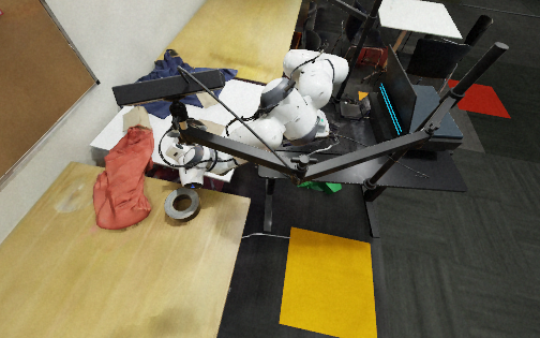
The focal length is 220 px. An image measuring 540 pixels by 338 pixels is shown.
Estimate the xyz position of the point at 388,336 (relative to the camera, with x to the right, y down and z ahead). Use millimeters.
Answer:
(732, 1030, 1444)

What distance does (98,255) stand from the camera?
2.886ft

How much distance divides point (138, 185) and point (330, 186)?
54.44 inches

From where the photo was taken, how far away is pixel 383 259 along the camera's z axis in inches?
66.19

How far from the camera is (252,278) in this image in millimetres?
1541

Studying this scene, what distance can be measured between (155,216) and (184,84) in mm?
811

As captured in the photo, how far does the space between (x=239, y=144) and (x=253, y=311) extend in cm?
140.6

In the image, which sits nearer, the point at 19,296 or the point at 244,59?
the point at 19,296

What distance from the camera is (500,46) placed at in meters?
0.485

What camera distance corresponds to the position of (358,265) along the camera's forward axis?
164.2 cm

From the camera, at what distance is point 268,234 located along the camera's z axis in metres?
1.701

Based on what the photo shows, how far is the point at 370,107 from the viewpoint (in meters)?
1.270

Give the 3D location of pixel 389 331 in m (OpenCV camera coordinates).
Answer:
(0.747, 1.008, 1.459)

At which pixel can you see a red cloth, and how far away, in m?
[117, 184], 0.967 m

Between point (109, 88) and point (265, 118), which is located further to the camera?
point (109, 88)

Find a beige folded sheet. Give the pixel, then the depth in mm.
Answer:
(138,114), 1216 mm

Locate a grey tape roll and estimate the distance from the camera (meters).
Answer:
(182, 218), 0.933 meters

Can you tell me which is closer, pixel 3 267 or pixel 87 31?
pixel 3 267

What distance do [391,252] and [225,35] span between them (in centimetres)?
215.2

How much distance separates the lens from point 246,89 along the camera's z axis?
1462 mm
